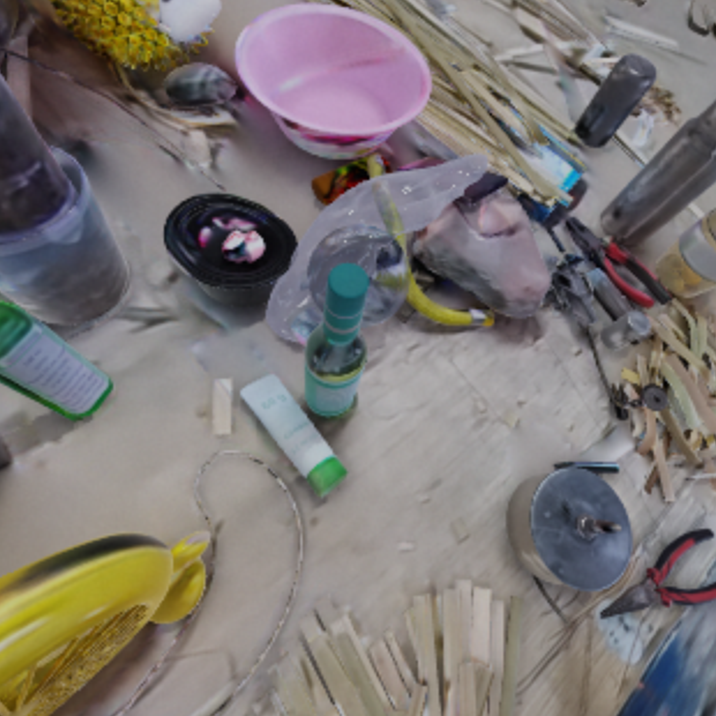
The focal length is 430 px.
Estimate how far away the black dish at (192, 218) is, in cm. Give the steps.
True span ≈ 12.2 cm
Opposite edges: (170, 210), (279, 277)
Apparent span = √((279 - 170)² + (277 - 210)²) = 128 px
Depth = focal length · true span / apparent span = 430 · 12.2 / 128 = 41.0 cm
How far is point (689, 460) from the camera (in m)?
0.488
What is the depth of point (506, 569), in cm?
41.6
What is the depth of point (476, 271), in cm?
48.5
